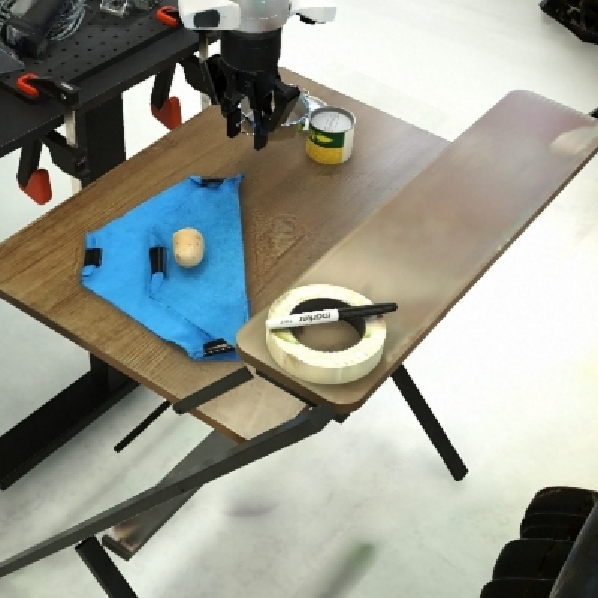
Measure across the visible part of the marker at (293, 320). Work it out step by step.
Real size ≈ 7.1 cm
Edge pixels: (266, 324), (337, 314)
Size in the image = sqrt((337 - 266)^2 + (324 - 314)^2) = 72 px
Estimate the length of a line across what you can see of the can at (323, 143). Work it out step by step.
Real size ≈ 6.2 cm
Edge pixels: (306, 142), (351, 147)
Size in the image = sqrt((351 - 306)^2 + (147 - 142)^2) = 45 px
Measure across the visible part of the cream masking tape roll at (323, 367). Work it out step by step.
Real size ≈ 10.7 cm
Edge pixels: (273, 359), (384, 346)
Size in the image = sqrt((384 - 273)^2 + (359 - 346)^2) = 112 px
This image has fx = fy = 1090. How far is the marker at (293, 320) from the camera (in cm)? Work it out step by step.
Distance = focal length * real size / size in the image = 1090 * 7.1 / 72 = 107.5 cm
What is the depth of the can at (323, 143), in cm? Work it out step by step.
Distance = focal length * real size / size in the image = 1090 * 6.2 / 45 = 150.2 cm
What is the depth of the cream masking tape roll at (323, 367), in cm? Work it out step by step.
Distance = focal length * real size / size in the image = 1090 * 10.7 / 112 = 104.1 cm
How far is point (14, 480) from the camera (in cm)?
186.1
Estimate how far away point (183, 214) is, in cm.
138.5
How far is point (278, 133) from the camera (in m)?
1.436
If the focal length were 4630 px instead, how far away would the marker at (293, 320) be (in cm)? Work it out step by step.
Distance = focal length * real size / size in the image = 4630 * 7.1 / 72 = 456.6 cm
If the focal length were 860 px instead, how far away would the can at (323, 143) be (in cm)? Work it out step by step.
Distance = focal length * real size / size in the image = 860 * 6.2 / 45 = 118.5 cm
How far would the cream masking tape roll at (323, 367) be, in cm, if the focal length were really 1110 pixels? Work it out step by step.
Distance = focal length * real size / size in the image = 1110 * 10.7 / 112 = 106.0 cm
